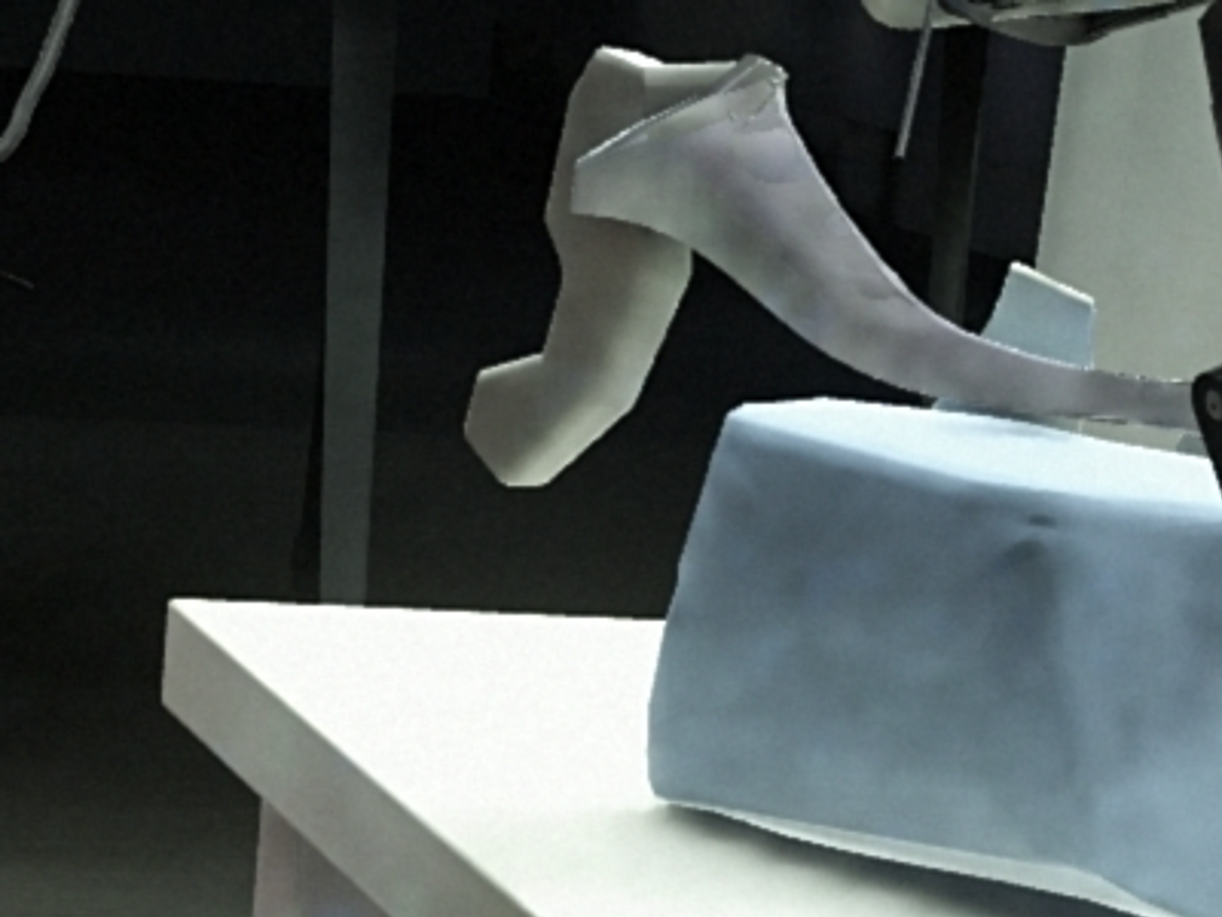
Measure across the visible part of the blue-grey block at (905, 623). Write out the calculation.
Actual size ≈ 12.6 cm
Opposite edges: (832, 846), (1024, 265)
Size in the image = √((1024 - 832)² + (846 - 265)²) = 612 px
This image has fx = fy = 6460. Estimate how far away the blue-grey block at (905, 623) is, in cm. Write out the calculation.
Distance = focal length × actual size / size in the image = 6460 × 12.6 / 612 = 133.0 cm
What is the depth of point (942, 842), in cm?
125.1
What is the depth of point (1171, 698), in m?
1.218
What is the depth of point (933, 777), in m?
1.249
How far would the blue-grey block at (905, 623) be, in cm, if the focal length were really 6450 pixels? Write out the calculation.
Distance = focal length × actual size / size in the image = 6450 × 12.6 / 612 = 132.8 cm
